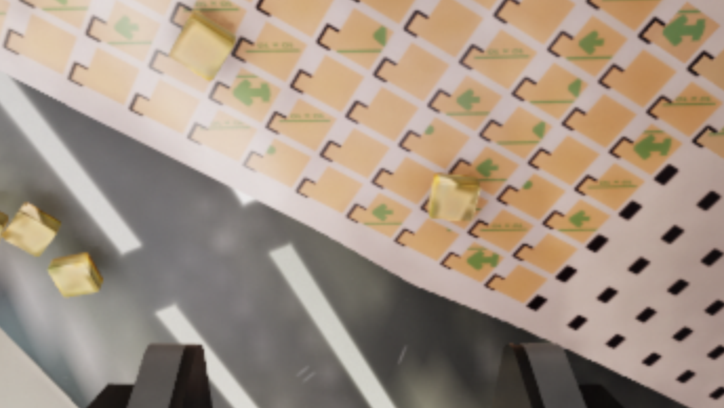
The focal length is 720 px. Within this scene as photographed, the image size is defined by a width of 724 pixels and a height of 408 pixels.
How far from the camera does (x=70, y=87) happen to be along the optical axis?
16.1cm

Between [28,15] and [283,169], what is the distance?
65 millimetres

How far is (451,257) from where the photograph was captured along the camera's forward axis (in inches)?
7.48

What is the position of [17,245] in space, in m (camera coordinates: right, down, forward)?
(-0.089, 0.011, 0.181)

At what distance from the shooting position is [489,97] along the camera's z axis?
0.165m

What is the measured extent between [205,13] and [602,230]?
111 mm

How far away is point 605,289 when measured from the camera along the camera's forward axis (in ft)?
0.647

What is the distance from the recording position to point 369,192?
0.178m

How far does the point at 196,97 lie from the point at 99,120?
0.079 ft

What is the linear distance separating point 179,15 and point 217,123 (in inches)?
1.01

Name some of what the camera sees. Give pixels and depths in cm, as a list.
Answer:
- yellow block [445, 205]: 17.4 cm

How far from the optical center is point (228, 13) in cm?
15.3

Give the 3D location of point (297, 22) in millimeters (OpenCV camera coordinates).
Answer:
(-14, -39, 154)

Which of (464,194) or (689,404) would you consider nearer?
(464,194)

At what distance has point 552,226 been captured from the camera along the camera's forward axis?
0.607 ft

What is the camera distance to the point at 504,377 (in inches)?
3.88

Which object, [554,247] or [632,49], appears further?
[554,247]

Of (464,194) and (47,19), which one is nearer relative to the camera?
(47,19)
